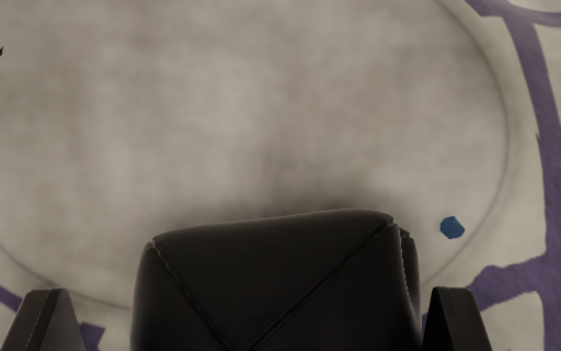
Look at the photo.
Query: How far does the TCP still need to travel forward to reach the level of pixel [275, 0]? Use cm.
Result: 0.7 centimeters
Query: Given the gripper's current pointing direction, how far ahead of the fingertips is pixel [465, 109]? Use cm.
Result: 0.9 centimeters
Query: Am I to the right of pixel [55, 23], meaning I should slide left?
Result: yes
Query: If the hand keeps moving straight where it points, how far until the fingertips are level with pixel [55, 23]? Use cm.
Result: 0.9 centimeters
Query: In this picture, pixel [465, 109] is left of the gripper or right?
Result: right
